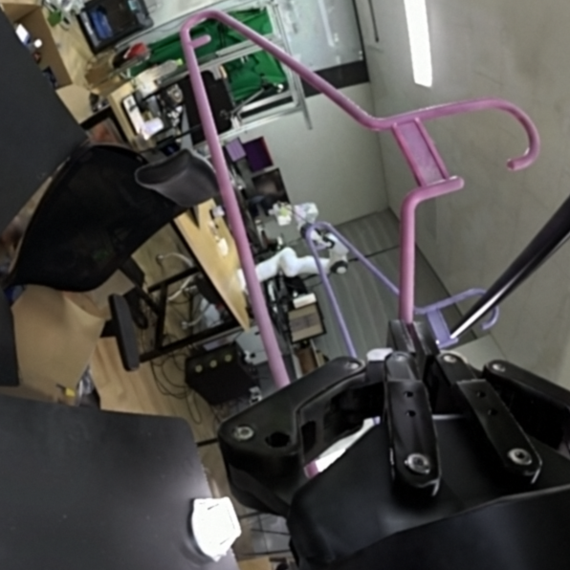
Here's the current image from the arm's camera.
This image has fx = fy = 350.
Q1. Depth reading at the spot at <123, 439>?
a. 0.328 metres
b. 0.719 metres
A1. b.

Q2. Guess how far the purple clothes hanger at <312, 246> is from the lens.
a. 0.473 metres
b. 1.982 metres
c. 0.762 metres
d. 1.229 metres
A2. a.

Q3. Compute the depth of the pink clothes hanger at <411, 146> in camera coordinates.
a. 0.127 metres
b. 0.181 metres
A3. b.

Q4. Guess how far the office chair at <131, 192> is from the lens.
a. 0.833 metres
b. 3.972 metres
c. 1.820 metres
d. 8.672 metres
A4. a.

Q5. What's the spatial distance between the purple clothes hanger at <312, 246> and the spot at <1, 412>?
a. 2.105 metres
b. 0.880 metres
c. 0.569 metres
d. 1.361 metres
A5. c.

